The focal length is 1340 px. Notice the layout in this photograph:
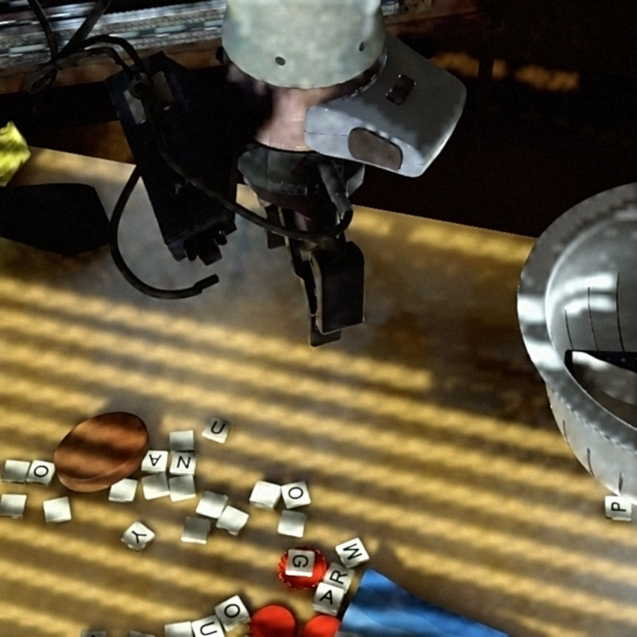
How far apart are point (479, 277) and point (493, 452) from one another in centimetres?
17.8

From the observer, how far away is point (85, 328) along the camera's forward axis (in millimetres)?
1114

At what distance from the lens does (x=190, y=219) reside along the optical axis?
697 millimetres

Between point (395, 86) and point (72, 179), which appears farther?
point (72, 179)

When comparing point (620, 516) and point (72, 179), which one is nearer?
point (620, 516)

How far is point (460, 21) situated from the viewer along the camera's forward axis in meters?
1.372

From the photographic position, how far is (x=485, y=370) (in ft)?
3.544

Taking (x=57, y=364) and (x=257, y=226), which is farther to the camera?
(x=257, y=226)

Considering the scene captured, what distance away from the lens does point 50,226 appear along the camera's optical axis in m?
1.166

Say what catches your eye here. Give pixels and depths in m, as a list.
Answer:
- letter tile (184, 459): 1.025 m

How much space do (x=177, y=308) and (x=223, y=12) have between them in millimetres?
355

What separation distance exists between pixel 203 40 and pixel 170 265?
0.985 feet

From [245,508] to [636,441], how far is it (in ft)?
1.004

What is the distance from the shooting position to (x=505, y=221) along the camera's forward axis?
2203 mm

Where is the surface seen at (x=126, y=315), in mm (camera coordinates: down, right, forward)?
(-2, -160, 1123)

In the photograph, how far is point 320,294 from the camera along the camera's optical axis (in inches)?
30.81

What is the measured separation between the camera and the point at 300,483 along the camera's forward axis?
1.010 metres

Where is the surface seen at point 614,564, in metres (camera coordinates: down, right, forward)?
(0.177, 0.213, 0.967)
